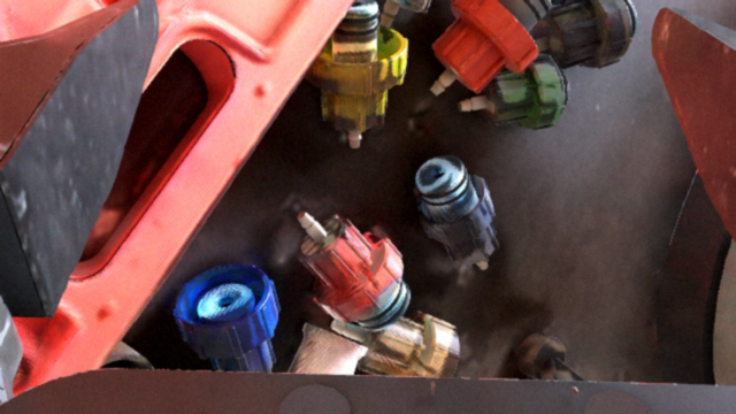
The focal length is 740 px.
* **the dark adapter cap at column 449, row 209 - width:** 4.7 cm.
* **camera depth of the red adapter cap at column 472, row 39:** 45.1 cm.
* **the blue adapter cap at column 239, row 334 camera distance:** 37.5 cm.
